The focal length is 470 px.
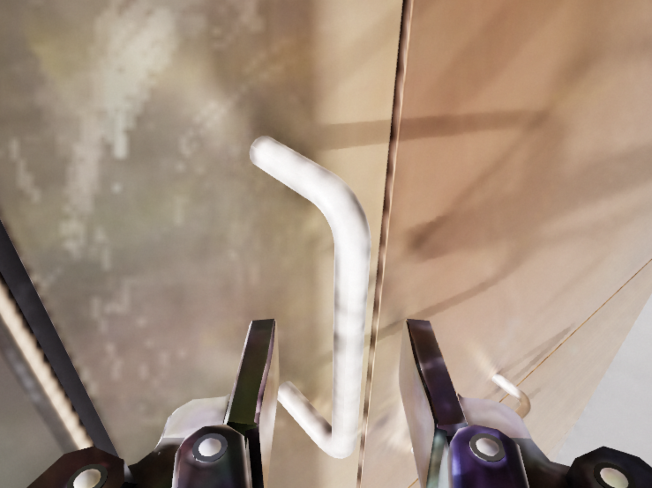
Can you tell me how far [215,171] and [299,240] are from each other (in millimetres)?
41

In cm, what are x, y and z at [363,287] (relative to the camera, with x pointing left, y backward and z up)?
(-0.8, -10.3, -1.0)

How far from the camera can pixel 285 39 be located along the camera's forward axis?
10.9cm

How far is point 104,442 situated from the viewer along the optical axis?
0.527 feet

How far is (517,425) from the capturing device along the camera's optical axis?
91 mm

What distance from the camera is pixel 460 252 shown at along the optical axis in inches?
8.86

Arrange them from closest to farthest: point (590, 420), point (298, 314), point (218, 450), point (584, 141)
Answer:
point (218, 450) < point (298, 314) < point (584, 141) < point (590, 420)

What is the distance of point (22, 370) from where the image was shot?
8.3cm

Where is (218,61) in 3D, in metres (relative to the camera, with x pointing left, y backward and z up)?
(0.023, -0.101, 0.040)

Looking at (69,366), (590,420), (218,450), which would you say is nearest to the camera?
(218,450)

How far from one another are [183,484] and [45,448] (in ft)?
0.133

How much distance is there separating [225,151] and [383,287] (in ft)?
0.335

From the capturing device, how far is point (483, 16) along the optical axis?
0.152 metres

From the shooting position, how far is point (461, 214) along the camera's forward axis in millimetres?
207

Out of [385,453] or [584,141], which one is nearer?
[584,141]

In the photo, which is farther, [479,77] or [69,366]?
[479,77]

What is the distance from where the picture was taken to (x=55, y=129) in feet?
0.284

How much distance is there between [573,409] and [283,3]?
935 millimetres

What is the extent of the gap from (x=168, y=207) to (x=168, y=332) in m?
0.038

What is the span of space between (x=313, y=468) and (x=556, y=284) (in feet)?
0.793

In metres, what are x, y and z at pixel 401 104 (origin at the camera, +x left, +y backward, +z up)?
(-0.024, -0.146, 0.044)

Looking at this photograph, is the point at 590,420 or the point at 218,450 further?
the point at 590,420

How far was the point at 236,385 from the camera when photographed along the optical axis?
0.097 metres
